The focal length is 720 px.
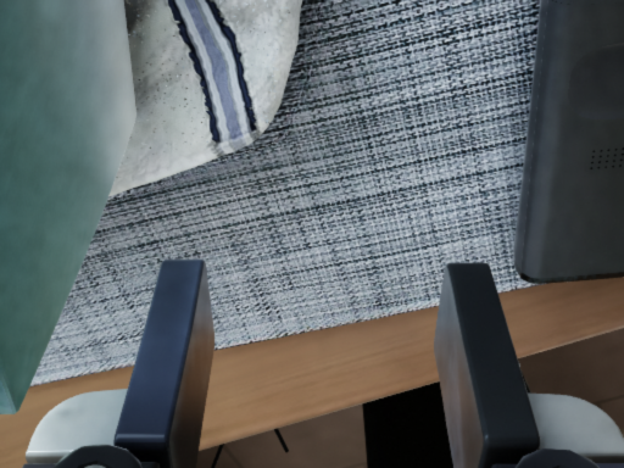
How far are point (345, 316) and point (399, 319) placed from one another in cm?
2.6

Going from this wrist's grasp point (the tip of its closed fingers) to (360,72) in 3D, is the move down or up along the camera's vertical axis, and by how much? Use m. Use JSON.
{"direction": "up", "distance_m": 0.070}

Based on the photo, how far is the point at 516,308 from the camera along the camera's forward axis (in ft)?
1.075

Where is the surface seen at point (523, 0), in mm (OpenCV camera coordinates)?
(71, -79, 241)

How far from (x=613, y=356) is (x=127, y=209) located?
114.1cm

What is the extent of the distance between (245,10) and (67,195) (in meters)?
0.088

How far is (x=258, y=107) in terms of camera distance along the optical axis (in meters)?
0.247

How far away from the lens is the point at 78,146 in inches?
6.76

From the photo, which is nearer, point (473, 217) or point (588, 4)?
point (588, 4)

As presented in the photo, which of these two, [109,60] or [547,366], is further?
[547,366]

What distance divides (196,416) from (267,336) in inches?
8.77

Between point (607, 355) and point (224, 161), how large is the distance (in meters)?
1.127

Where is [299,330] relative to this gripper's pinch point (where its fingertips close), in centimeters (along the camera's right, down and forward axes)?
(-0.8, 3.3, 20.4)

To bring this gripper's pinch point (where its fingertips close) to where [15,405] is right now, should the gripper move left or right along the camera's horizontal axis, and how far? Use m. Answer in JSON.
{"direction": "left", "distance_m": 0.063}

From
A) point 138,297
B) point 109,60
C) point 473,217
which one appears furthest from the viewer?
point 138,297

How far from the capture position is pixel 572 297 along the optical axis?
12.75 inches

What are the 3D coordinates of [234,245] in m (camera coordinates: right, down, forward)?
(-0.033, 0.005, 0.303)

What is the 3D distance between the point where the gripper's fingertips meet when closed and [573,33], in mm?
146

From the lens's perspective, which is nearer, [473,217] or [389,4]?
[389,4]

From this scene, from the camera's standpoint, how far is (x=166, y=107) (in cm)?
25.2

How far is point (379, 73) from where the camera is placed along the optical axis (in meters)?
0.257

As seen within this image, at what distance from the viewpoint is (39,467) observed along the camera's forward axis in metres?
0.089

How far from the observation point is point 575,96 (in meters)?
0.236

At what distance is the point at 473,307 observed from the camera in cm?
10.8

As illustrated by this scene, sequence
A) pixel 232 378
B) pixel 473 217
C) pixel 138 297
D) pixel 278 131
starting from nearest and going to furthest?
pixel 278 131 → pixel 473 217 → pixel 138 297 → pixel 232 378

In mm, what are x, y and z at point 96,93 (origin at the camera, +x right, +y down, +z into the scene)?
(-56, -37, 186)

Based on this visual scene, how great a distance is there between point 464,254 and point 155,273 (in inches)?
5.27
